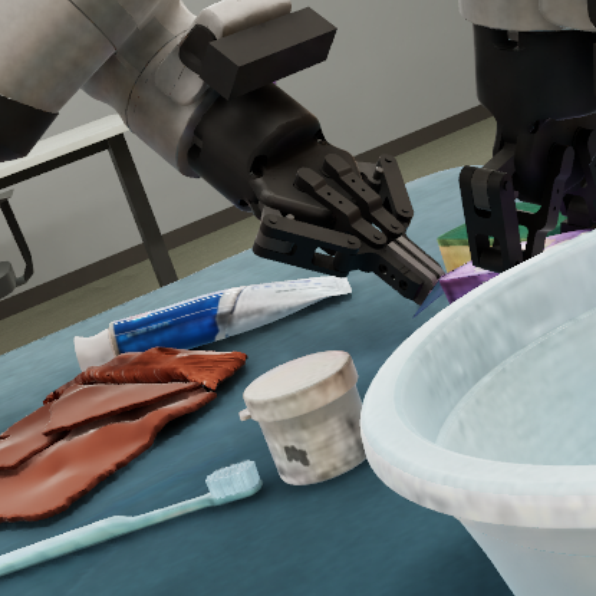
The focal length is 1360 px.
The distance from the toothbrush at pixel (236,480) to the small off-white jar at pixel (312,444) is 4.4 centimeters.
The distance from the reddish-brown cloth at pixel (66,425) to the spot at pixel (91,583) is 20.2 centimeters.
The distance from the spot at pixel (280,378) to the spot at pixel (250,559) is 9.9 centimeters.
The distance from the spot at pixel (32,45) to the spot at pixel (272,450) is 27.7 centimeters.
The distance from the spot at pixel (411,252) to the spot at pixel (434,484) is 45.4 centimeters.
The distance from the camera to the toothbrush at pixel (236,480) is 66.0 centimeters.
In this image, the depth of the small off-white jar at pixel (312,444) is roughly 64.2 centimeters.
